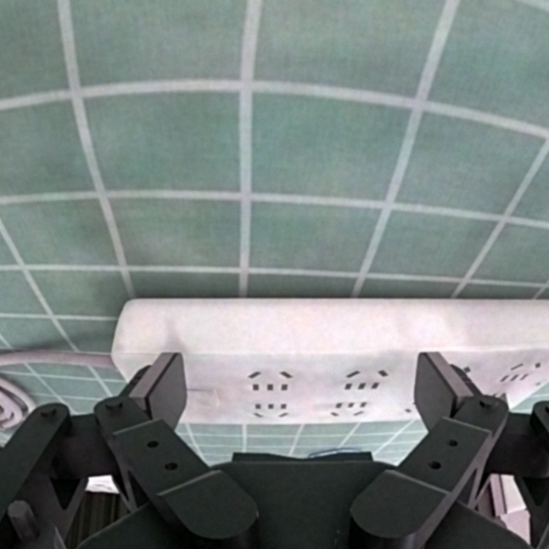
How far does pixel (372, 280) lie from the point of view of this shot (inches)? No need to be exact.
about 7 in
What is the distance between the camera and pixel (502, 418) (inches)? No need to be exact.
about 4 in
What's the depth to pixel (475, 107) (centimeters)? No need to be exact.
about 10 cm
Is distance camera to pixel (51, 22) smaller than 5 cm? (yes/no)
no
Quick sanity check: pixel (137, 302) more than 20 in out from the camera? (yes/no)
no
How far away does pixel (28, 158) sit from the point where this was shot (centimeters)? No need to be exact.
about 12 cm
